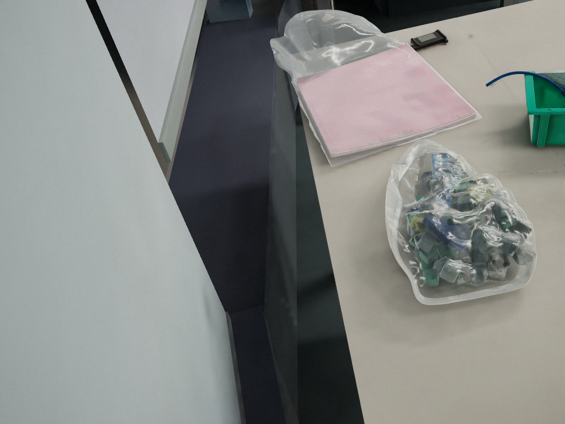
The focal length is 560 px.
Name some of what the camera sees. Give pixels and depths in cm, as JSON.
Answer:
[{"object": "blue cable", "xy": [522, 72], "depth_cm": 96.9}]

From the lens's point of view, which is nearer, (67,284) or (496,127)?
(67,284)

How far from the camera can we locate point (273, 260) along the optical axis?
145.2 cm

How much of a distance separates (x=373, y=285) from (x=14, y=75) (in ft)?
1.82

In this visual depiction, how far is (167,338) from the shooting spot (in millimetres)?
649

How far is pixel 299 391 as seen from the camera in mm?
1563

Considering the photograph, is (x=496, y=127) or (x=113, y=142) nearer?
(x=113, y=142)

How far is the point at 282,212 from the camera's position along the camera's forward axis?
1720 mm

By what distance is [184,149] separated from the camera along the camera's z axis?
1.66 m

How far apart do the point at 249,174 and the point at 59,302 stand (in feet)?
3.77

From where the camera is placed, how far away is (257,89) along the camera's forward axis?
1.83m

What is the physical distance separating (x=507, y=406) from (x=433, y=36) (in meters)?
0.86

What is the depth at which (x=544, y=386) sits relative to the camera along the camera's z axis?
0.66m

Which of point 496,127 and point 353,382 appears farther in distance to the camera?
point 353,382

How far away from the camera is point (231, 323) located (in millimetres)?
1178

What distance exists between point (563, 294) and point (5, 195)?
2.231 feet

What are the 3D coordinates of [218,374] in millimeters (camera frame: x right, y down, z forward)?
(-103, 260, 896)

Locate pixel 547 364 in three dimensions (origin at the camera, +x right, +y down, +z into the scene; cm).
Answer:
(32.0, 18.4, 67.7)
